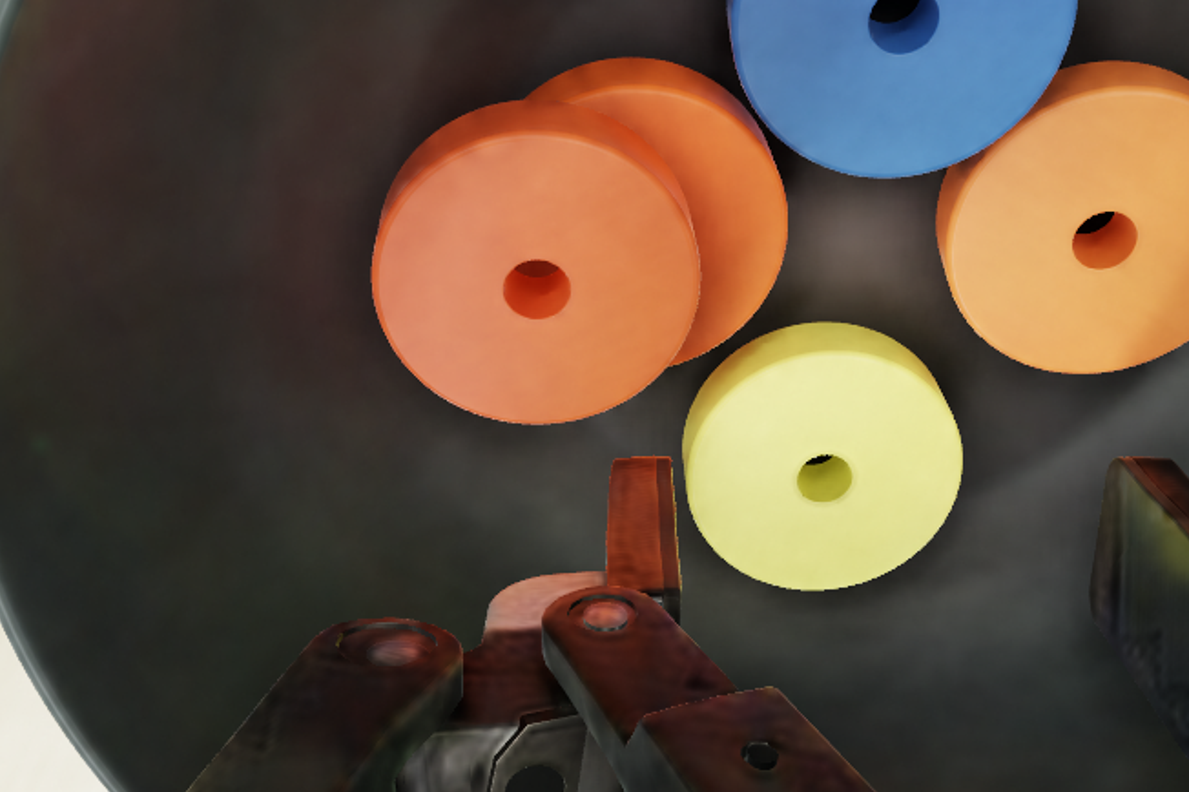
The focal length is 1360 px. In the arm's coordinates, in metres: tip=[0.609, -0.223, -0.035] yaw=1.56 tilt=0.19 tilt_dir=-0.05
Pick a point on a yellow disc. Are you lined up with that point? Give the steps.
Yellow disc: pixel (843, 384)
Spot straight below the gripper: (867, 487)
Error right in the image: about -0.004 m
Error up in the image: about 0.015 m
Image right, in the arm's axes = (cos(yaw), sin(yaw)) = (cos(1.56), sin(1.56)) = (0.011, 1.000)
Image up, in the arm's axes = (-sin(yaw), cos(yaw)) = (-1.000, 0.011)
Move = error right * image right + error up * image up = -0.004 * (0.011, 1.000) + 0.015 * (-1.000, 0.011) = (-0.015, -0.004) m
New position = tip + move = (0.609, -0.223) + (-0.015, -0.004) = (0.594, -0.227) m
Distance to move = sqrt((-0.015)^2 + (-0.004)^2) = 0.016 m
Lined up (within 0.02 m)? 0.016 < 0.02, so yes
